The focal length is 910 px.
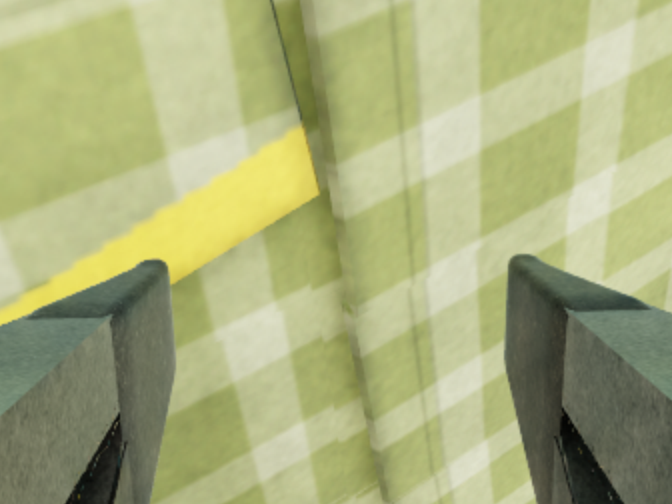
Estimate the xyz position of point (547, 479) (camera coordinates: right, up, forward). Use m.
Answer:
(0.021, -0.022, 0.092)

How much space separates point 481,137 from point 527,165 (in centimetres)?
1.9

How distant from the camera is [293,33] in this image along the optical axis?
0.468 feet

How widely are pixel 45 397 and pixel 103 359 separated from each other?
0.046 feet

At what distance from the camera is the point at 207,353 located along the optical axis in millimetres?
179

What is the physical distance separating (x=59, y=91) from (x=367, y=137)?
0.056 metres

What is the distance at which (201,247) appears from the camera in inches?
6.08

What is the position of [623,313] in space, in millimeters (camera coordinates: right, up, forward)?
(26, -5, 82)

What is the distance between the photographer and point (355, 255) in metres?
0.177

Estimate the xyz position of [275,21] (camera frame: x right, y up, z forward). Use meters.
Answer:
(-0.009, 0.035, 0.134)

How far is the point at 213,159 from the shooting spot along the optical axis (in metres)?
0.144

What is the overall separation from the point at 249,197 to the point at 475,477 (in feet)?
0.481

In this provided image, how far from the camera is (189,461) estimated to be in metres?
0.197

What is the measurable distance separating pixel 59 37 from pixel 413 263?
0.306ft

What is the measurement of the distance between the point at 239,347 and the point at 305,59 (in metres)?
0.063

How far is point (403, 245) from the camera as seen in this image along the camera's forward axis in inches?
7.23

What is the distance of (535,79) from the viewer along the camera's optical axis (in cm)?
17.4

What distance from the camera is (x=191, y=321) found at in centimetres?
17.1
